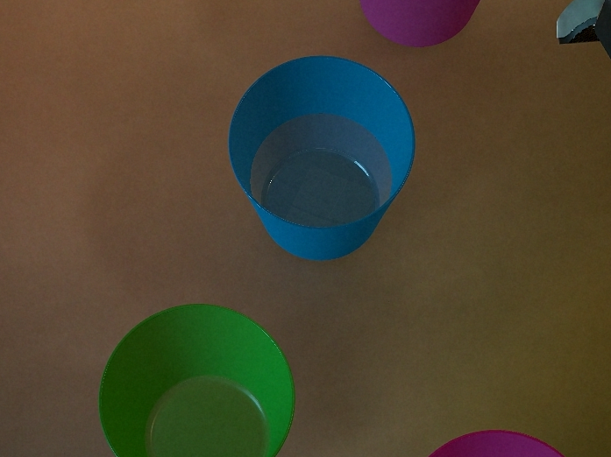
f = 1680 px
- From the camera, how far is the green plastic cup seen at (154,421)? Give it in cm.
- Around 75.6 centimetres
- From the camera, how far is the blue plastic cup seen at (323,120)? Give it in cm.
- Around 76.3 centimetres
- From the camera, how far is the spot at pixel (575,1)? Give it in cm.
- Around 59.6 centimetres
